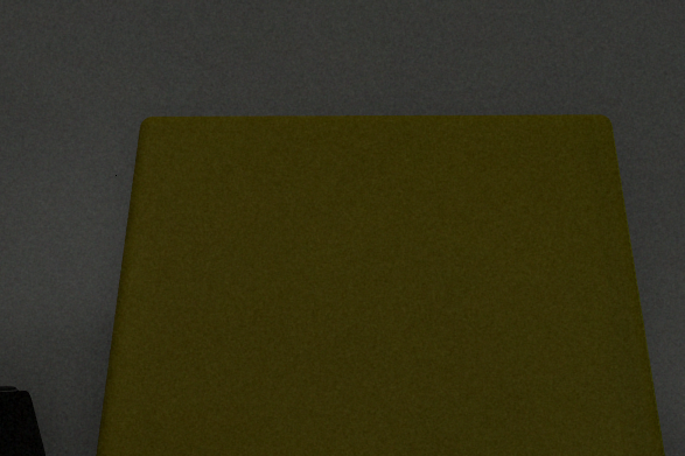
The lateral shift required before the jaws line up with point 466,79 is 21 millimeters to the right.
Measured along the approach axis, the fingertips are short of point 15,205 by 54 millimeters.
To line the gripper up with point 409,5, it needs to move 12 millimeters to the right.
For the fingertips to be even with point 409,5, the arm must advance 91 millimeters.
The approach depth from the fingertips to point 466,79 is about 75 millimeters.
The side offset from the fingertips to point 15,205 works out to 55 millimeters to the left.
